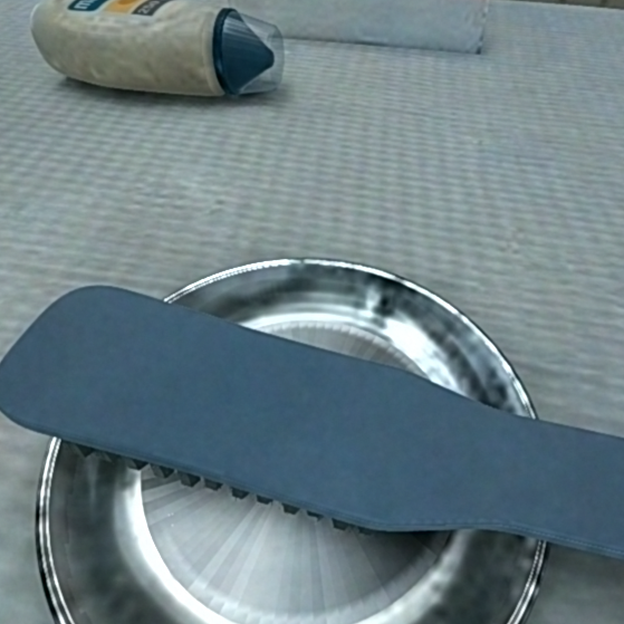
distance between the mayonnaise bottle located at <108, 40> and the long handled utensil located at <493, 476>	29.7 cm
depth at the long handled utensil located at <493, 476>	8.3 cm
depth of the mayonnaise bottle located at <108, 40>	25.3 cm
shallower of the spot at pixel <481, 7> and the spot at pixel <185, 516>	the spot at pixel <185, 516>
